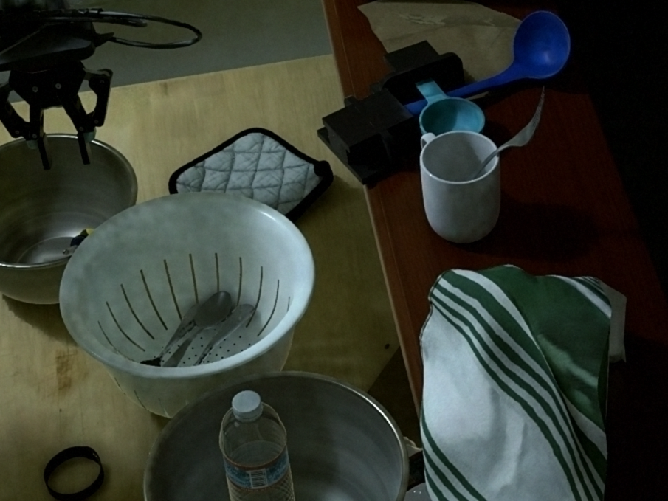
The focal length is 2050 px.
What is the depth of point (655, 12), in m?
3.416
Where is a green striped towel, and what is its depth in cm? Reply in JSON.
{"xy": [503, 323], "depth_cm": 187.3}
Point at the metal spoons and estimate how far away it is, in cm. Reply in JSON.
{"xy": [211, 311], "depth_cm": 226.3}
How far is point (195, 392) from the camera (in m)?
2.095
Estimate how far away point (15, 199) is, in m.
2.400
